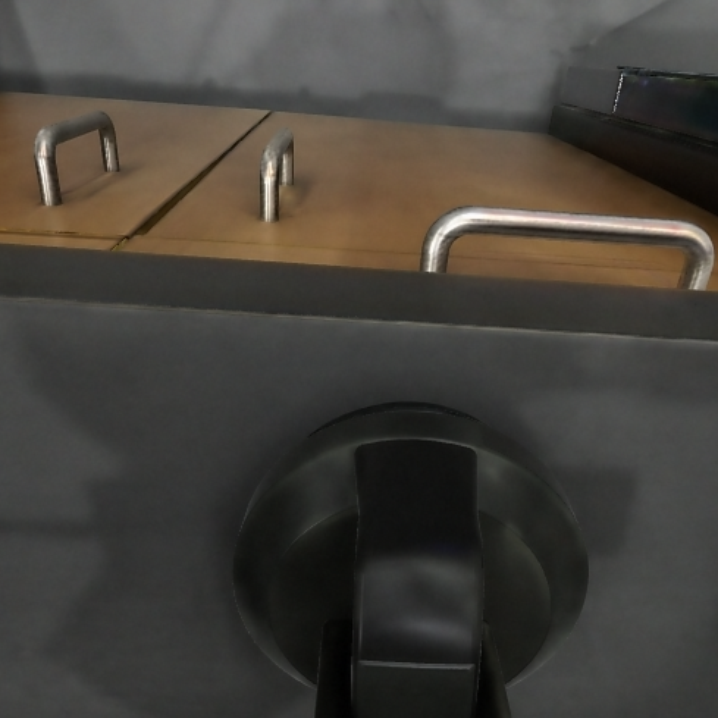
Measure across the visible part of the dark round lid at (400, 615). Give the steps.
True size ≈ 6.8 cm
Edge pixels: (240, 525), (519, 682)
Size in pixels = √((519 - 240)² + (682 - 525)²) = 320 px
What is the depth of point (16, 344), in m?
0.14
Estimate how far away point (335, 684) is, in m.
0.11
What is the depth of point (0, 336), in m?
0.14
